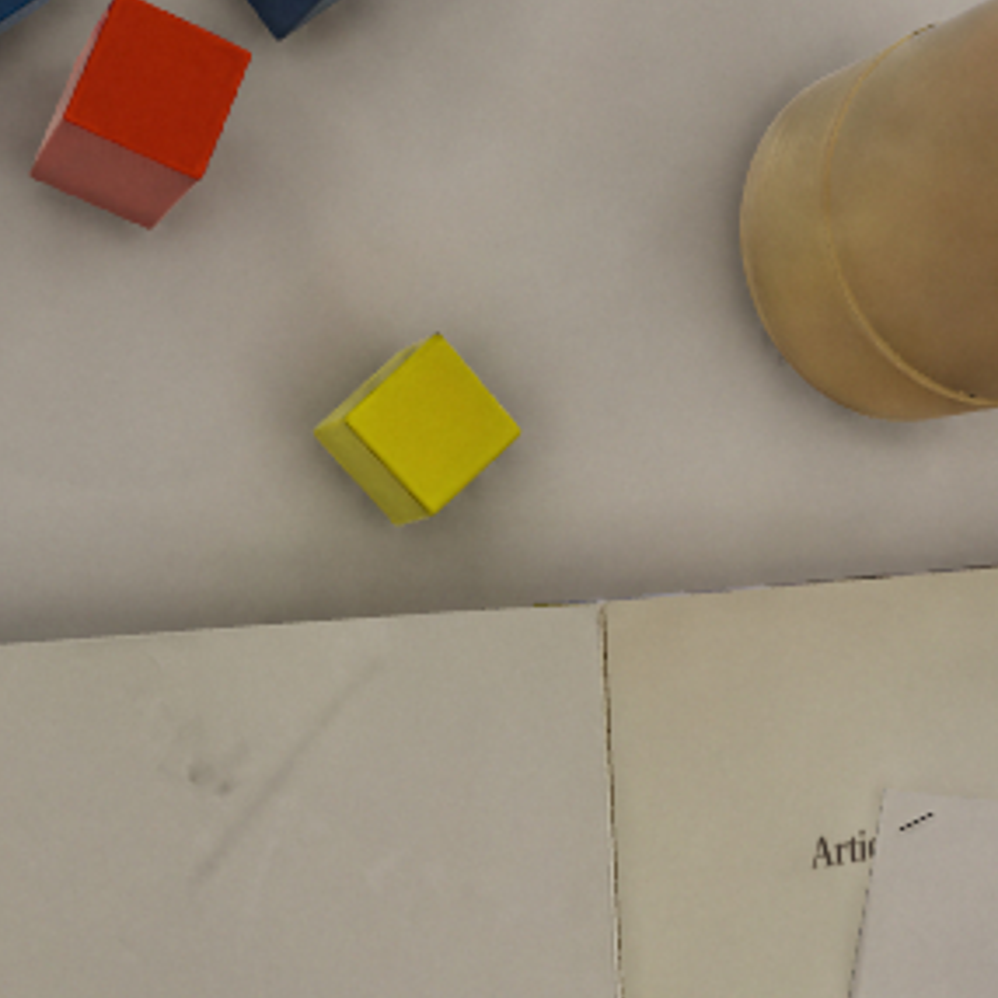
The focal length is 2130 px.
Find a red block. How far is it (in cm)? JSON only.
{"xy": [113, 141], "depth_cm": 42.0}
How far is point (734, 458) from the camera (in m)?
0.539
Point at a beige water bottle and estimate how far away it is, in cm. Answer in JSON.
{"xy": [985, 179], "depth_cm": 43.3}
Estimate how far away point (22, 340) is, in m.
0.470
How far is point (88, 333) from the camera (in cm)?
47.6
